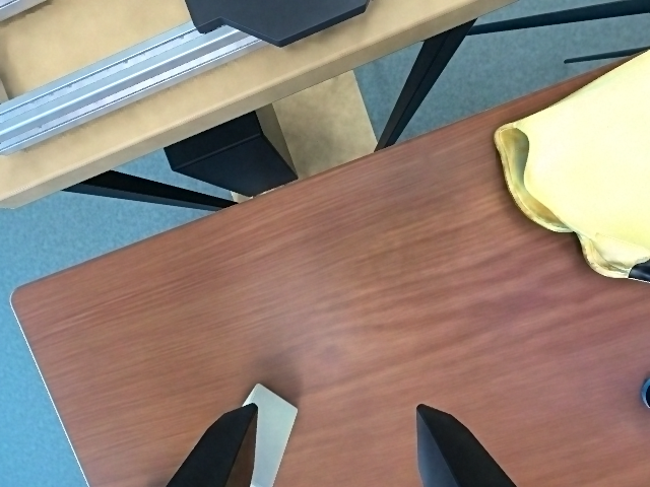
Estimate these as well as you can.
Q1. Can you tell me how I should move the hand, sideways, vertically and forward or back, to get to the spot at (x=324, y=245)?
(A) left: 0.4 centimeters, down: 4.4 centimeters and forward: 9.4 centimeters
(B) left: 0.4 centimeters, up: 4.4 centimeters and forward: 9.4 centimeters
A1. B

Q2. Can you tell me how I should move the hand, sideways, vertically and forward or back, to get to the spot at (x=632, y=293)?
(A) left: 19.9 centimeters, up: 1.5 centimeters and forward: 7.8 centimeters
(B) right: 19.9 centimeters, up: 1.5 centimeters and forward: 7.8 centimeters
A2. B

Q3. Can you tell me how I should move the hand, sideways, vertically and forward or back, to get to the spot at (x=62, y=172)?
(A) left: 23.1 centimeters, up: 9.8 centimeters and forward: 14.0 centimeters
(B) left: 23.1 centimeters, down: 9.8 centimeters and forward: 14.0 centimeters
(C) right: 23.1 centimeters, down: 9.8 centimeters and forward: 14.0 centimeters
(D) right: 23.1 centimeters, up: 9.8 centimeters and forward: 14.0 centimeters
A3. A

